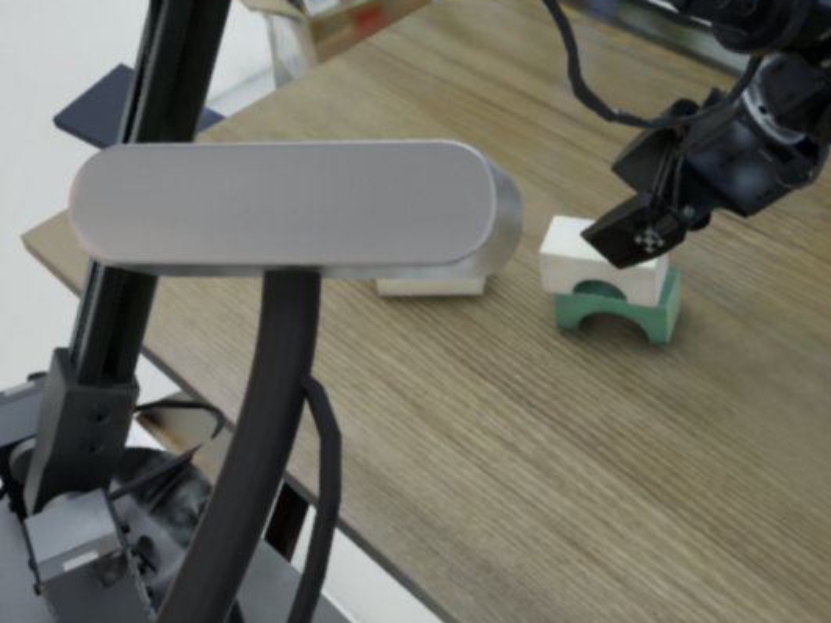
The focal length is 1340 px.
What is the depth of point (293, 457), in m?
0.671
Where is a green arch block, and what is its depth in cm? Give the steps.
Position in the image: (570, 318)
Opposite edges: (554, 306), (678, 306)
Apparent size = 678 - 554 = 124 px
Real size ~ 6.6 cm
Depth = focal length * real size / apparent size = 1340 * 6.6 / 124 = 71.3 cm
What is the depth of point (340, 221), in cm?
25.6
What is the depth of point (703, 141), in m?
0.614
